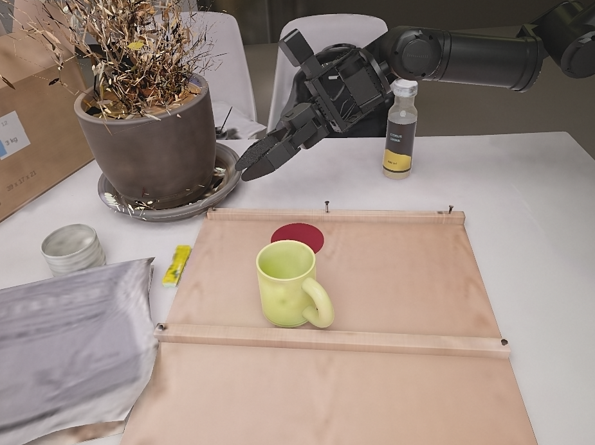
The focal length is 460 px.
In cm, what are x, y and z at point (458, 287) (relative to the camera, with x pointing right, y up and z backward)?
(23.9, -9.7, -67.5)

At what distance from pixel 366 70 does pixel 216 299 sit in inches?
16.65

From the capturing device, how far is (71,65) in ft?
3.038

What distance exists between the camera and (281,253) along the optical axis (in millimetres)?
639

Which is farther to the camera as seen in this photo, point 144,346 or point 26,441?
point 144,346

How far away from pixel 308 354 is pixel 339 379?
54 mm

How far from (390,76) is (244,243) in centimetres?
38.7

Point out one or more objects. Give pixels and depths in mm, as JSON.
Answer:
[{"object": "small round ribbed container", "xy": [83, 245], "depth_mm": 721}, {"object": "potted dried plant", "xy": [136, 138], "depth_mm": 727}, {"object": "yellow green mug", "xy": [278, 280], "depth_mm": 569}, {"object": "small yellow strip", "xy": [173, 268], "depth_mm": 726}, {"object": "labelled bottle", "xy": [402, 133], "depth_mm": 852}, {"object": "printed papers", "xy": [79, 379], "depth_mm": 575}]

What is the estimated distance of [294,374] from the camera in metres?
0.571

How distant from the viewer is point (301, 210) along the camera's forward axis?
0.814m

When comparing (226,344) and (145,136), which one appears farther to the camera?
(145,136)

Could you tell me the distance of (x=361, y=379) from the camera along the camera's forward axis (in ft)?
1.842

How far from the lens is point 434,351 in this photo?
0.579 metres

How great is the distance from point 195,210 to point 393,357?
1.436 feet

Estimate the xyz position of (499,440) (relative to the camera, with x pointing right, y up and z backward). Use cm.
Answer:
(22.1, -23.9, -49.6)

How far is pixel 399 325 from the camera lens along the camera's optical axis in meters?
0.624

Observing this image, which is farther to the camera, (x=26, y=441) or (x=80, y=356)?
(x=80, y=356)

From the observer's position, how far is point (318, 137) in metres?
0.711
